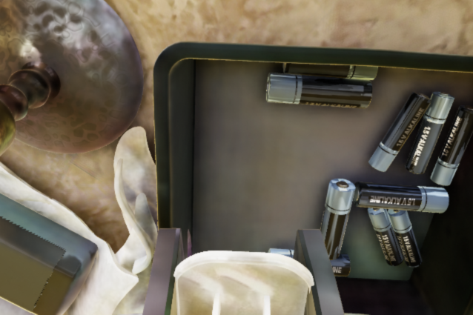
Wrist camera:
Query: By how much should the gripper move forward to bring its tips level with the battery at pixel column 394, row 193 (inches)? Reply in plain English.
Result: Measured along the approach axis, the fingertips are short of the battery at pixel column 394, row 193 by 3.1 inches.
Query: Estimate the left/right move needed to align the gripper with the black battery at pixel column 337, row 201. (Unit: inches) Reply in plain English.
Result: The lateral shift required before the jaws line up with the black battery at pixel column 337, row 201 is 2.3 inches to the right.
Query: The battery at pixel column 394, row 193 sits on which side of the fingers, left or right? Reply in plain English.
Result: Compared with the jaws, the battery at pixel column 394, row 193 is off to the right.
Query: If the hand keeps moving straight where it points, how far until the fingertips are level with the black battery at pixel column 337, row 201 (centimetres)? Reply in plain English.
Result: Counting only the direction the gripper points, the black battery at pixel column 337, row 201 is ahead of the jaw tips by 7.7 centimetres.
